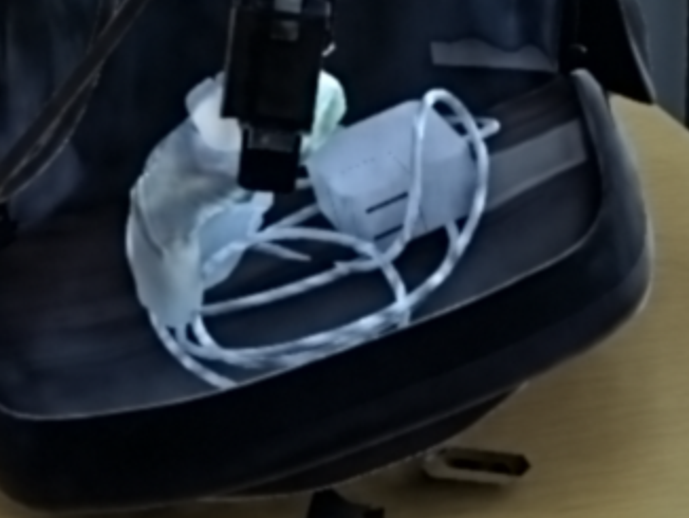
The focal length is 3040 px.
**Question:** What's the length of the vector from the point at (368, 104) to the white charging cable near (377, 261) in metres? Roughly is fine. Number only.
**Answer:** 0.2

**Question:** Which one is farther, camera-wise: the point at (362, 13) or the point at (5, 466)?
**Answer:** point at (362, 13)

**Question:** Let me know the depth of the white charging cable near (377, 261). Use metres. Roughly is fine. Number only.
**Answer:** 1.2

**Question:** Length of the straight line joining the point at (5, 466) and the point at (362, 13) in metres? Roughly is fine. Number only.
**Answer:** 0.3

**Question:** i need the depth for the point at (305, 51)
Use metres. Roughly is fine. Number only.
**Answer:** 1.1

